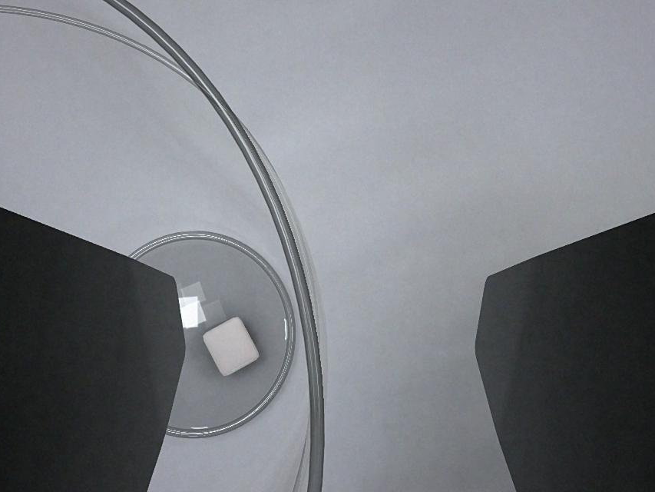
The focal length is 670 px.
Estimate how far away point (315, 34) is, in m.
0.22
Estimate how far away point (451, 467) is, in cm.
20.6
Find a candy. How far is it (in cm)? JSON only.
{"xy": [230, 340], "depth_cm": 20.2}
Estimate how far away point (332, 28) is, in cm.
22.1
